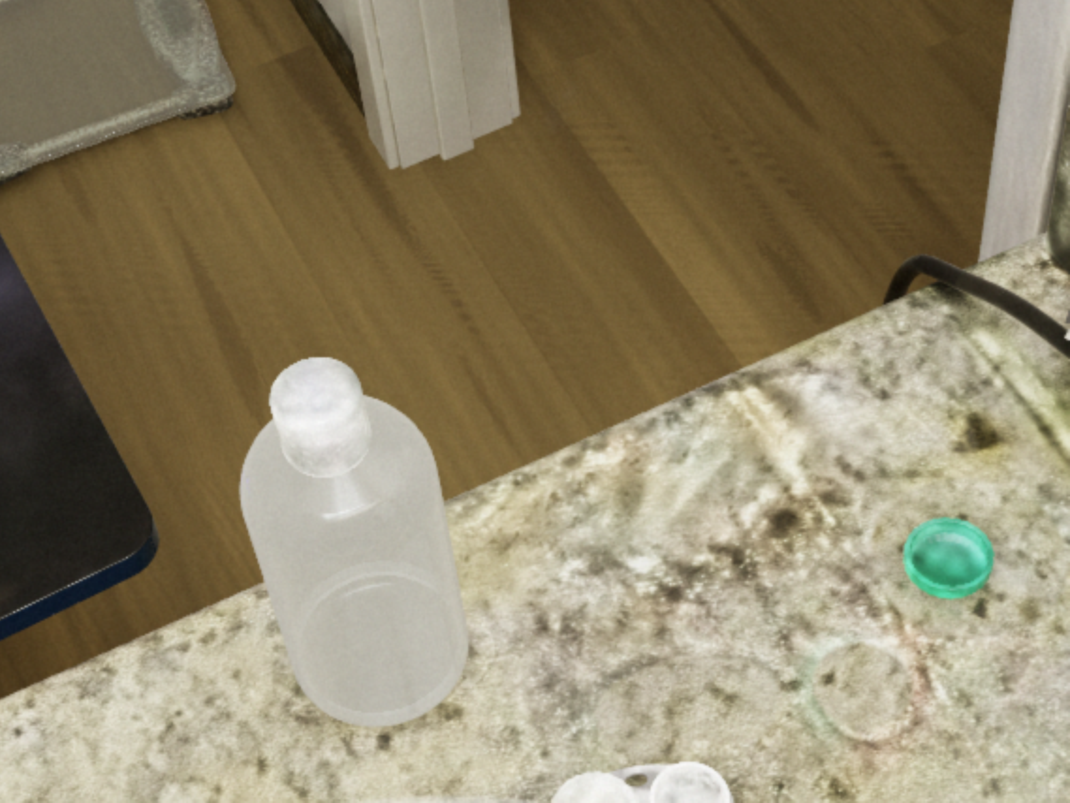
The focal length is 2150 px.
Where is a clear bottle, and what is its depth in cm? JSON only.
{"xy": [399, 659], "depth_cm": 74.5}
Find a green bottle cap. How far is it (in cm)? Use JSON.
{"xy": [933, 561], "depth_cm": 79.0}
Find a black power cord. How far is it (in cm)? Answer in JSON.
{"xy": [1025, 309], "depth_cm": 78.5}
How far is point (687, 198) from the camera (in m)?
2.046
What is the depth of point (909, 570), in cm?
78.2
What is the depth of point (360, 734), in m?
0.783
